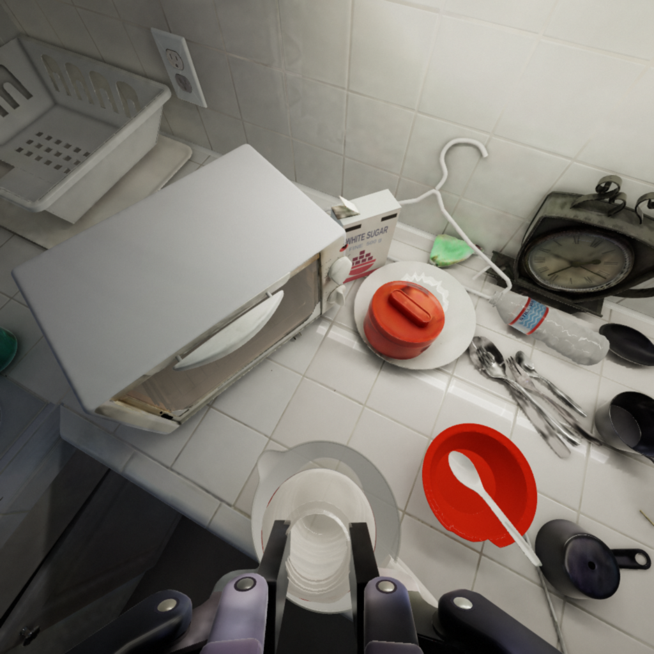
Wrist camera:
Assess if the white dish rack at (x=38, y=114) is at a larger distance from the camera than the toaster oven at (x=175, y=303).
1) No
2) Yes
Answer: 2) Yes
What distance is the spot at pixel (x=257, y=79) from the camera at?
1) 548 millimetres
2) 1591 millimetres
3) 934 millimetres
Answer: 1) 548 millimetres
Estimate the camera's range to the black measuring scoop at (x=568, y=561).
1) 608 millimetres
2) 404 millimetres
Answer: 2) 404 millimetres
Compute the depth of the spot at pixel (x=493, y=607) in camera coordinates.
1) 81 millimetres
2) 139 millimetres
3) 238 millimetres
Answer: 1) 81 millimetres
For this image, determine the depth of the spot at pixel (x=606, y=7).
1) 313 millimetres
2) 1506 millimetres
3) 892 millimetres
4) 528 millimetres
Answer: 1) 313 millimetres
